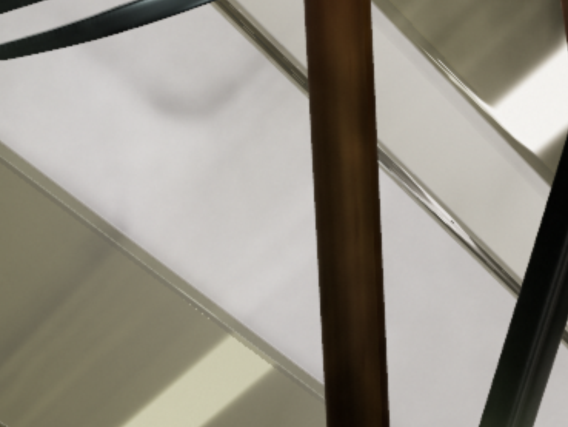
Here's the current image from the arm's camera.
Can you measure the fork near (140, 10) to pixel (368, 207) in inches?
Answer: Around 1.6 inches.
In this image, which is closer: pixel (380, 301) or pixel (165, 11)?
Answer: Pixel (380, 301) is closest.
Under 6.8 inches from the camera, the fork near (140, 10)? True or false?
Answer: true
